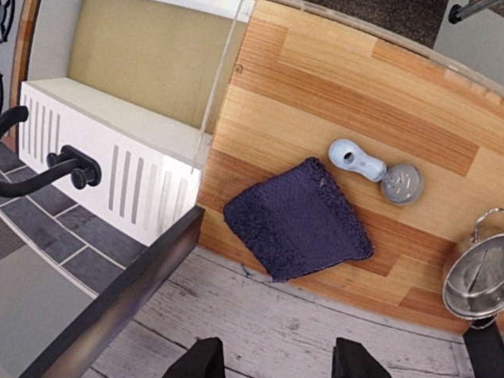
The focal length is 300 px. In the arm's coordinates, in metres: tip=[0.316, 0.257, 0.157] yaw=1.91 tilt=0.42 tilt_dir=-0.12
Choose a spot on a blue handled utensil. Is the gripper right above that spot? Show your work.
Blue handled utensil: at (398, 182)
Going straight down, the gripper lands at: (315, 226)
Error right in the image ~ 0.065 m
Error up in the image ~ 0.046 m
Image right, in the arm's axes = (cos(yaw), sin(yaw)) = (cos(1.91), sin(1.91)) = (-0.333, 0.943)
Image up, in the arm's axes = (-sin(yaw), cos(yaw)) = (-0.943, -0.333)
Move = error right * image right + error up * image up = 0.065 * (-0.333, 0.943) + 0.046 * (-0.943, -0.333) = (-0.065, 0.046) m
Target = tip + move = (0.316, 0.257) + (-0.065, 0.046) = (0.251, 0.303) m
Distance to move = sqrt((-0.065)**2 + 0.046**2) = 0.080 m
Lined up (within 0.02 m)? 0.080 >= 0.02, so no
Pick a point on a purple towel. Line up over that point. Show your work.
Purple towel: at (305, 198)
Going straight down, the gripper lands at: (315, 226)
Error right in the image ~ -0.009 m
Error up in the image ~ 0.025 m
Image right, in the arm's axes = (cos(yaw), sin(yaw)) = (cos(1.91), sin(1.91)) = (-0.333, 0.943)
Image up, in the arm's axes = (-sin(yaw), cos(yaw)) = (-0.943, -0.333)
Move = error right * image right + error up * image up = -0.009 * (-0.333, 0.943) + 0.025 * (-0.943, -0.333) = (-0.021, -0.017) m
Target = tip + move = (0.316, 0.257) + (-0.021, -0.017) = (0.295, 0.240) m
Distance to move = sqrt((-0.021)**2 + (-0.017)**2) = 0.027 m
Lined up before the move (within 0.02 m)? 0.027 >= 0.02, so no
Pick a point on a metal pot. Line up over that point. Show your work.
Metal pot: at (493, 253)
Going straight down, the gripper lands at: (315, 226)
Error right in the image ~ 0.179 m
Error up in the image ~ -0.031 m
Image right, in the arm's axes = (cos(yaw), sin(yaw)) = (cos(1.91), sin(1.91)) = (-0.333, 0.943)
Image up, in the arm's axes = (-sin(yaw), cos(yaw)) = (-0.943, -0.333)
Move = error right * image right + error up * image up = 0.179 * (-0.333, 0.943) + (-0.031) * (-0.943, -0.333) = (-0.030, 0.179) m
Target = tip + move = (0.316, 0.257) + (-0.030, 0.179) = (0.286, 0.436) m
Distance to move = sqrt((-0.030)**2 + 0.179**2) = 0.181 m
Lined up before the move (within 0.02 m)? 0.181 >= 0.02, so no
